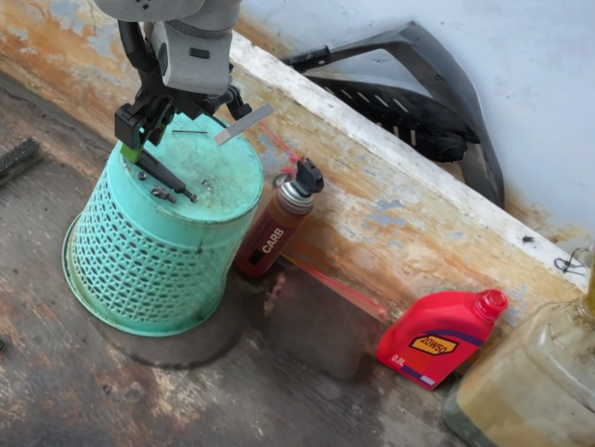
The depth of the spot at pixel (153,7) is 27 inches.
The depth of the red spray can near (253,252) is 47 inches.
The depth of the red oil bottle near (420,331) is 46 inches.
